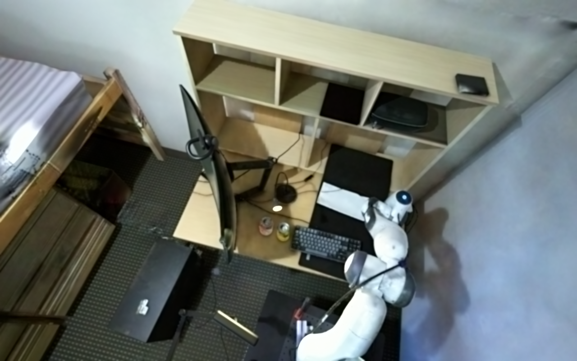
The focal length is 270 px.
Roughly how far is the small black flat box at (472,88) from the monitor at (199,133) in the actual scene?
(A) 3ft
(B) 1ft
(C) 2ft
A
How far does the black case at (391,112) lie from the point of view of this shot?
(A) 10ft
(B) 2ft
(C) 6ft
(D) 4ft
D
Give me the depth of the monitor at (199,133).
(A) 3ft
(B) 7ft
A
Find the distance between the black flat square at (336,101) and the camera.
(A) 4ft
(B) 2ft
A
